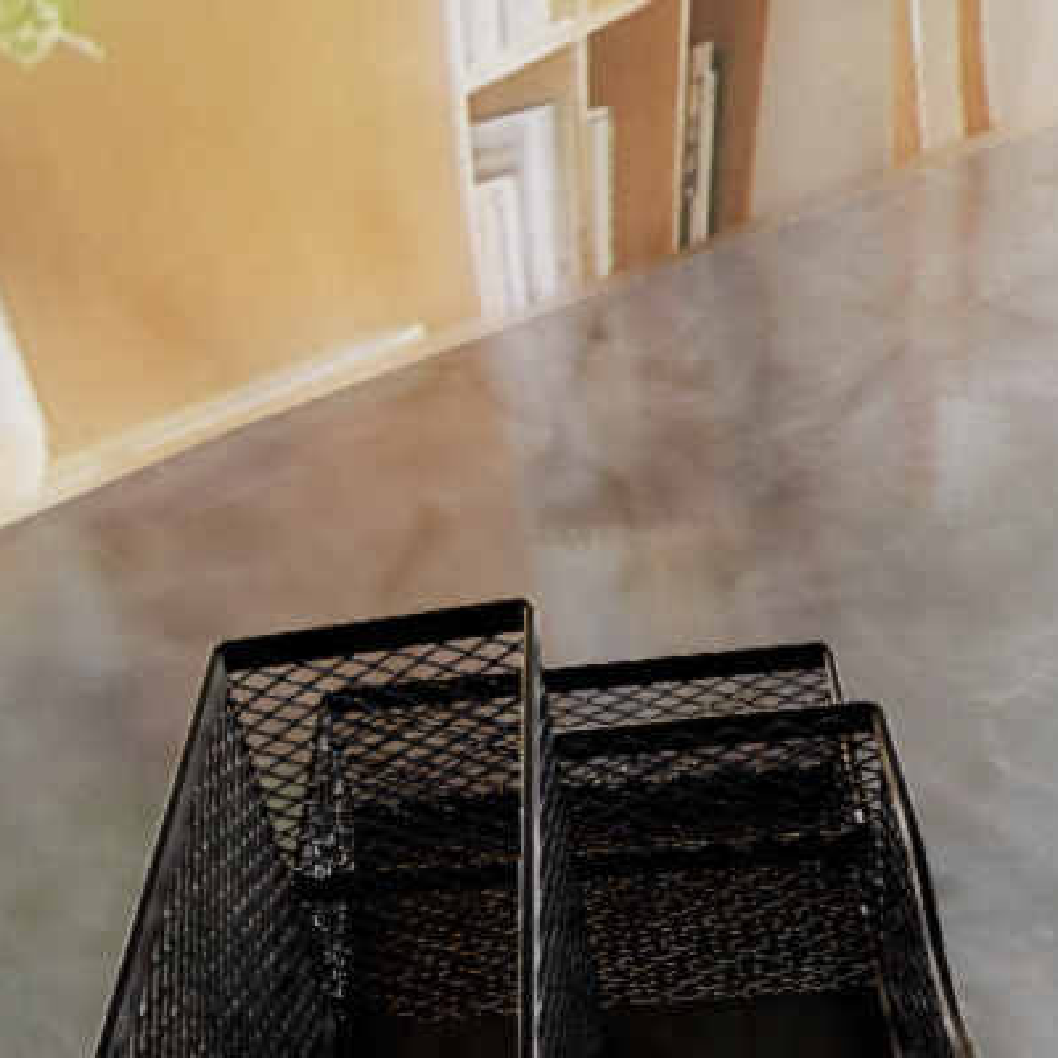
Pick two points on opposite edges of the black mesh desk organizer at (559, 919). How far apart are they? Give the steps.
True span ≈ 11.5 cm
Edge pixels: (158, 827), (919, 827)
Apparent span = 919 − 158 = 761 px
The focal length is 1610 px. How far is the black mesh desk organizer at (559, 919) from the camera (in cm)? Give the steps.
Distance = focal length × true span / apparent span = 1610 × 11.5 / 761 = 24.3 cm
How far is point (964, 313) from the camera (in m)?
0.497
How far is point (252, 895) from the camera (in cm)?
25.6
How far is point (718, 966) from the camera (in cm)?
30.1
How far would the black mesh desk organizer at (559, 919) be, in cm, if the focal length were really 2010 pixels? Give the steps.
Distance = focal length × true span / apparent span = 2010 × 11.5 / 761 = 30.4 cm
